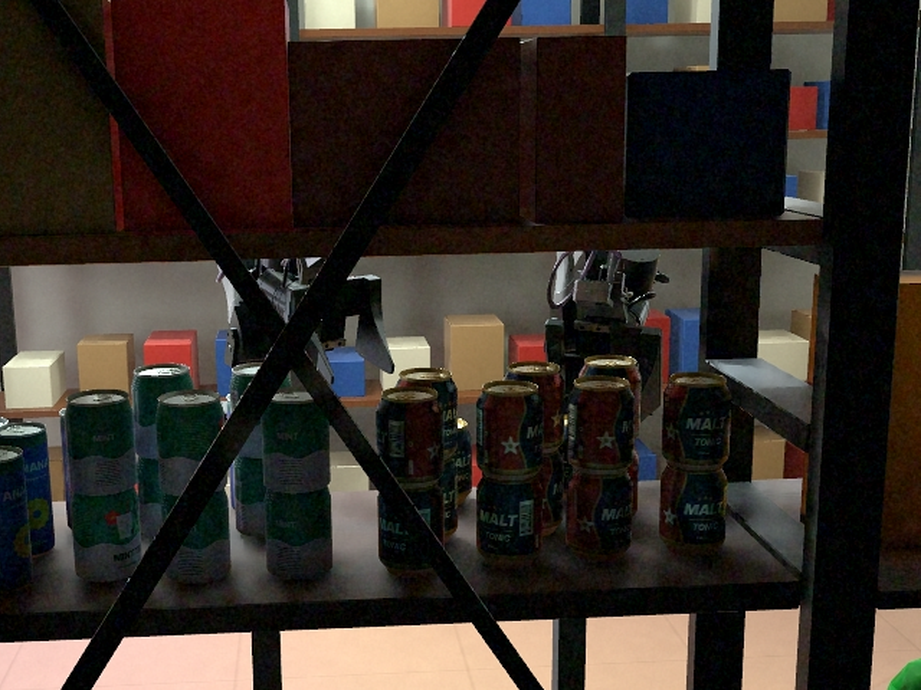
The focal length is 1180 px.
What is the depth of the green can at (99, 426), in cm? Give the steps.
Actual size ≈ 10.7 cm
Endpoints: (97, 389), (103, 494)
Size in the image = sqrt((103 - 97)^2 + (494 - 389)^2) = 105 px
Distance = focal length * actual size / size in the image = 1180 * 10.7 / 105 = 120.2 cm
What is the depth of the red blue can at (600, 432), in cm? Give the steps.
Actual size ≈ 10.2 cm
Endpoints: (600, 375), (600, 474)
Size in the image = 474 - 375 = 99 px
Distance = focal length * actual size / size in the image = 1180 * 10.2 / 99 = 121.6 cm
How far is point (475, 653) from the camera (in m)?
3.172
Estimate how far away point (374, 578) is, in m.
1.137
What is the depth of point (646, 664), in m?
3.089
